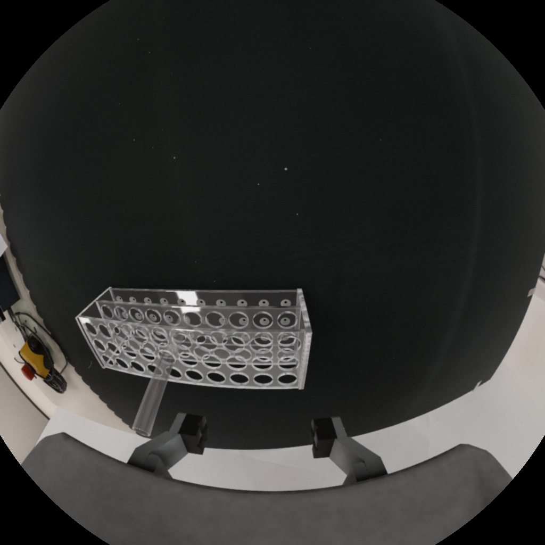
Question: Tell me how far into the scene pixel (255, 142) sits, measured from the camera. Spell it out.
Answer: seven inches

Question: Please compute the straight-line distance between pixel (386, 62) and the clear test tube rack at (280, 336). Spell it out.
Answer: twelve inches

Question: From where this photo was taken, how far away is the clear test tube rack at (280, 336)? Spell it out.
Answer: seven inches

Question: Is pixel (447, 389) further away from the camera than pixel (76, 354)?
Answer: yes

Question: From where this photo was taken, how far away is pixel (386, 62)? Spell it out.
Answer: five inches

